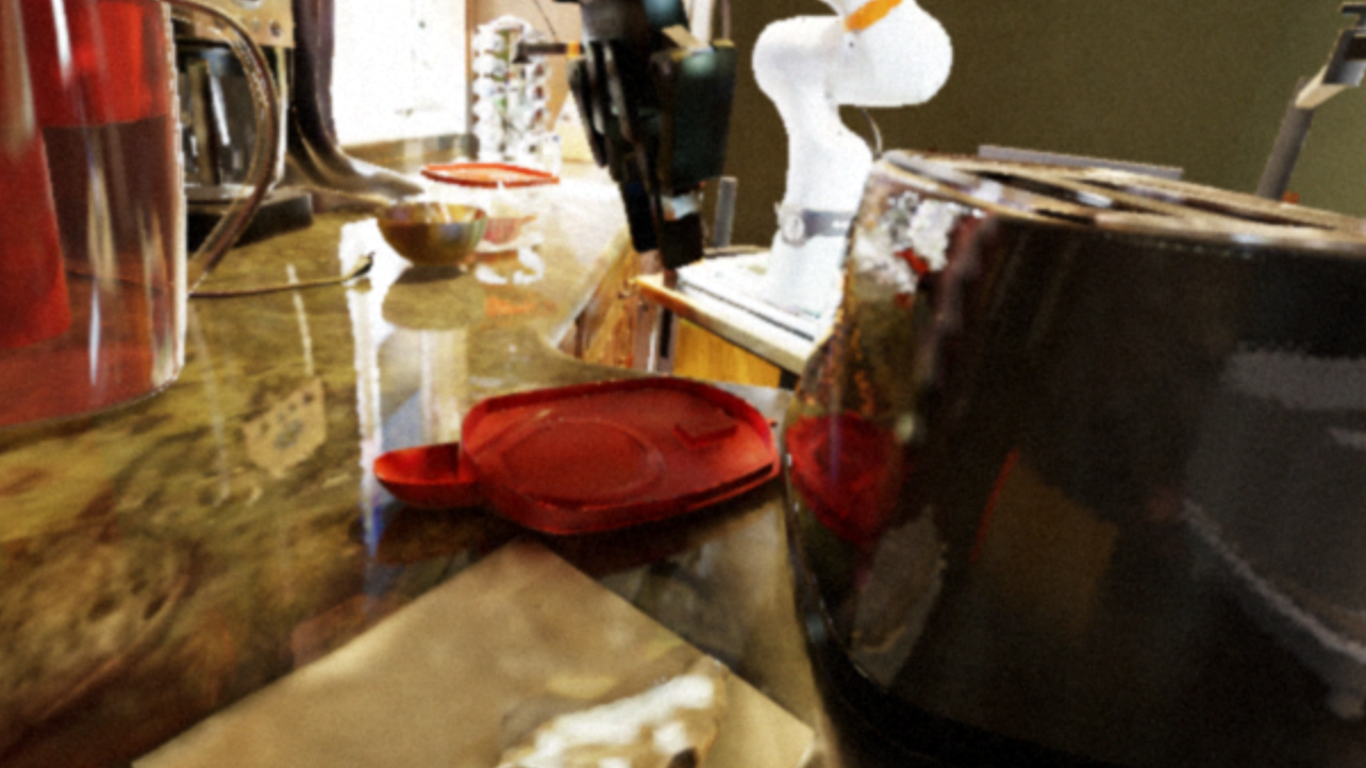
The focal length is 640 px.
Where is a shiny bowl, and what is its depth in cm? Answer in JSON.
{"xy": [417, 232], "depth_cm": 66.5}
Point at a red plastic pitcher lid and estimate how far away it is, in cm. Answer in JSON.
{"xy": [535, 466], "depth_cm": 35.1}
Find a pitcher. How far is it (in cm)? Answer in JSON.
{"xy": [37, 117], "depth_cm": 31.2}
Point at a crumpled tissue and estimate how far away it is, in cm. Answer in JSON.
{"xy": [626, 739], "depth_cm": 18.6}
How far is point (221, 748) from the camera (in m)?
0.197
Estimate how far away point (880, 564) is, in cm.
21.9
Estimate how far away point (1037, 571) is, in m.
0.190
